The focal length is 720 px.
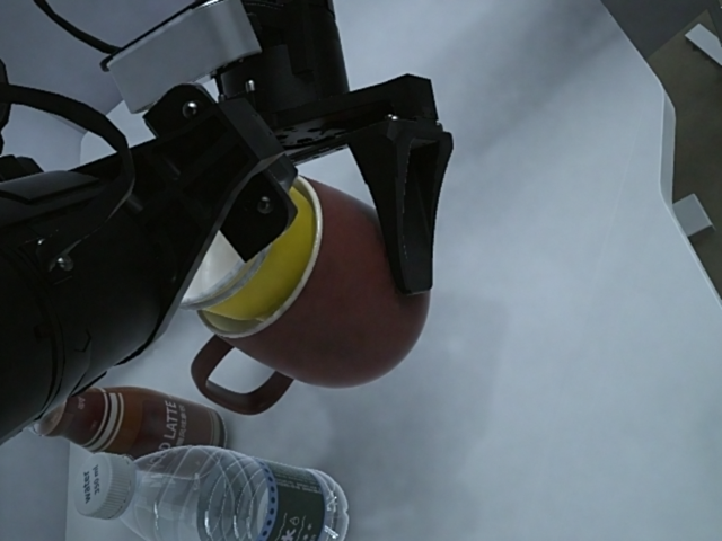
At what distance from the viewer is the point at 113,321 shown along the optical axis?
0.628ft

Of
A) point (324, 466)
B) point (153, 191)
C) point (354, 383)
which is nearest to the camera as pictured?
point (153, 191)

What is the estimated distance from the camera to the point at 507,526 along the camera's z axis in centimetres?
40.2

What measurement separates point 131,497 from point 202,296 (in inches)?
5.49

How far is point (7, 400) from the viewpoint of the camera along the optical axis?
0.513ft

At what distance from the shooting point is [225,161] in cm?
20.0

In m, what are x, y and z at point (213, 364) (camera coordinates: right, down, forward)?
(-0.068, 0.043, 0.333)

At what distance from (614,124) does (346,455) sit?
27.7cm

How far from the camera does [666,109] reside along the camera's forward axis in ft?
1.44

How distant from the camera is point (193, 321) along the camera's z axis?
2.102 ft

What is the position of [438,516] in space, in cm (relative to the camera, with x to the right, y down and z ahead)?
(4.6, 14.7, 43.0)

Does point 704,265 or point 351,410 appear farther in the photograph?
point 704,265

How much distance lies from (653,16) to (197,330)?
81.4cm

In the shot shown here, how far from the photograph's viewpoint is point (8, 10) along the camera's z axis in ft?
2.58

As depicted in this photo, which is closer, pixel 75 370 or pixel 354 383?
pixel 75 370

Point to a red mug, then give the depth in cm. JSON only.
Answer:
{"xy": [333, 325], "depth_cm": 30.3}

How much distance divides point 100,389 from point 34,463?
215 mm

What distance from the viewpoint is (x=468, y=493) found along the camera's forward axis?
0.42 m
